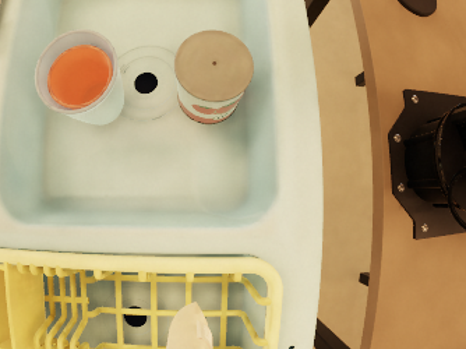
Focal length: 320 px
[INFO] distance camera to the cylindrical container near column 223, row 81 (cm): 17.3
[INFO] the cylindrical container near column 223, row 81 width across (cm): 4.3
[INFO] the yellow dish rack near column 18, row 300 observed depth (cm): 17.3
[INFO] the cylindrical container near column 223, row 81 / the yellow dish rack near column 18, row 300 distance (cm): 17.9
